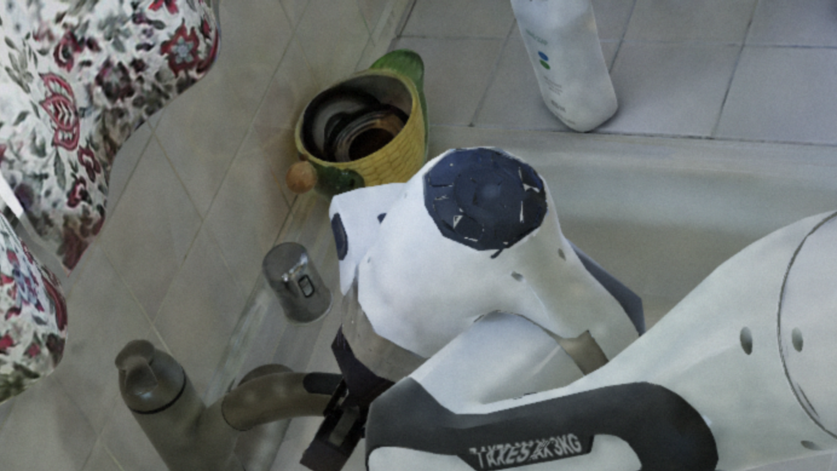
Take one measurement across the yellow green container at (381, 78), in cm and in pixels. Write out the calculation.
True size ~ 12.1 cm
Opposite edges: (296, 144), (427, 109)
Size in the image = sqrt((427 - 296)**2 + (144 - 109)**2) = 136 px
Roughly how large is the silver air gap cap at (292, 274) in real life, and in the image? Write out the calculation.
True size ~ 7.8 cm
Opposite edges: (278, 244), (317, 323)
Size in the image = sqrt((317 - 278)**2 + (323 - 244)**2) = 88 px
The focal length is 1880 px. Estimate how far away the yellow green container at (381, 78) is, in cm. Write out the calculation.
Depth = focal length * true size / size in the image = 1880 * 12.1 / 136 = 167.3 cm
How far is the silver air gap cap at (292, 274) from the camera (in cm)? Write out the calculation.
Depth = focal length * true size / size in the image = 1880 * 7.8 / 88 = 166.6 cm
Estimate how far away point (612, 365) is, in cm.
91.2
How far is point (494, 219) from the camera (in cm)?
101.9
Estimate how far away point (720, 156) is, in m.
1.602
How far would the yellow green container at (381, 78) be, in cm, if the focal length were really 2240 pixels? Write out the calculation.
Depth = focal length * true size / size in the image = 2240 * 12.1 / 136 = 199.3 cm
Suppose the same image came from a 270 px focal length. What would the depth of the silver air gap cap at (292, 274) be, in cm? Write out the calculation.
Depth = focal length * true size / size in the image = 270 * 7.8 / 88 = 23.9 cm
